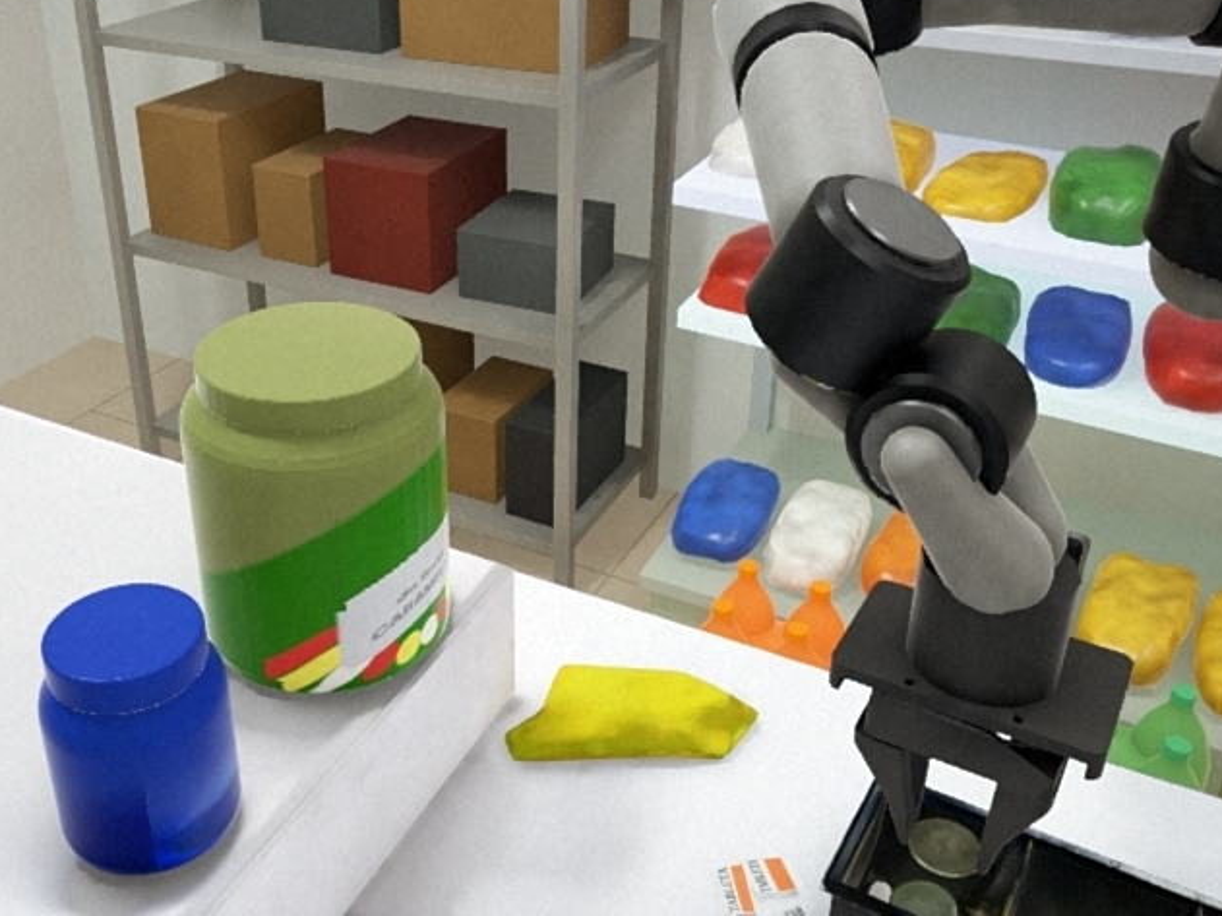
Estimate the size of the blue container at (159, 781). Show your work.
Physical size ≈ 10.9 cm
Edges: (114, 585), (161, 871)
Size in the image = √((161 - 114)² + (871 - 585)²) = 290 px
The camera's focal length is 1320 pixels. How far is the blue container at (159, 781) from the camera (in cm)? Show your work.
Depth = focal length × physical size / size in the image = 1320 × 10.9 / 290 = 49.6 cm
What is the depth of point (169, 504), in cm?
74.4
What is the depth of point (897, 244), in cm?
44.7
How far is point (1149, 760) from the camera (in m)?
1.660
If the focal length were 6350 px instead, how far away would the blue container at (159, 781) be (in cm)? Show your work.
Depth = focal length × physical size / size in the image = 6350 × 10.9 / 290 = 238.7 cm
